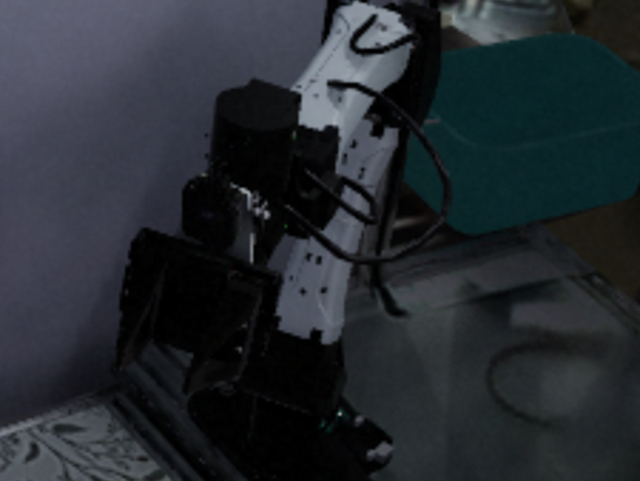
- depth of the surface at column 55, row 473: 5.6 feet.
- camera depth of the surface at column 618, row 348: 6.5 feet.
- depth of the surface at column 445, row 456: 5.9 feet.
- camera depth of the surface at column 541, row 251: 6.9 feet.
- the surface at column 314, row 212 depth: 4.5 feet.
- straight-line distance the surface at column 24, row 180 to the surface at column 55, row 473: 0.9 feet.
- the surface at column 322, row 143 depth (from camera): 4.6 feet.
